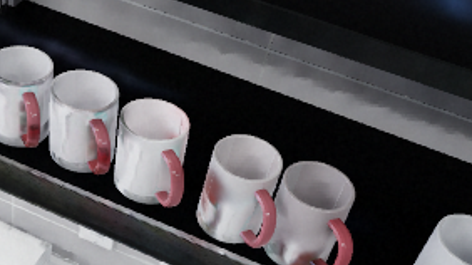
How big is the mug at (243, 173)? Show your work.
Real span ≈ 11.6 cm
Endpoints: (231, 242), (251, 136)
Span in the image = √((251 − 231)² + (242 − 136)²) = 108 px
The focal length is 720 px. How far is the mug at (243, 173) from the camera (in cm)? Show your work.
Depth = focal length × real span / span in the image = 720 × 11.6 / 108 = 77.3 cm
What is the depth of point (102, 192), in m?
0.815
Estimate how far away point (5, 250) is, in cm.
134.0
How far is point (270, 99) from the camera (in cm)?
98.6
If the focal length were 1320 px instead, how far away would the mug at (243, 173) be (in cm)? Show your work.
Depth = focal length × real span / span in the image = 1320 × 11.6 / 108 = 141.8 cm
